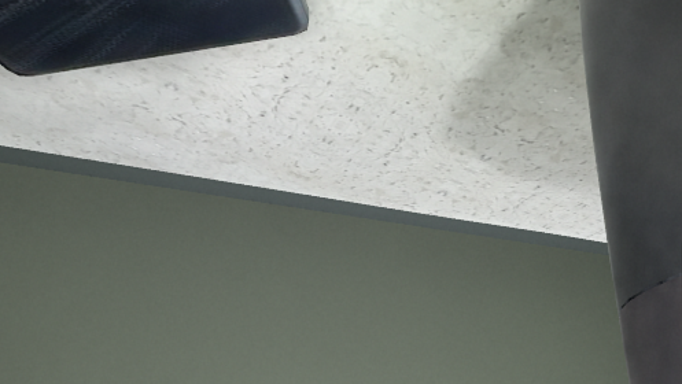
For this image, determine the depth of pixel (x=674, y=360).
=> approx. 281 mm
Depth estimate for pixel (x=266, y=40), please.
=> approx. 441 mm
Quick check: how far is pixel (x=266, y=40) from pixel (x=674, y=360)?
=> approx. 257 mm
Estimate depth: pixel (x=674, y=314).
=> approx. 284 mm
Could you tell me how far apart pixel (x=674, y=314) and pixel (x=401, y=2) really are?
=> approx. 204 mm
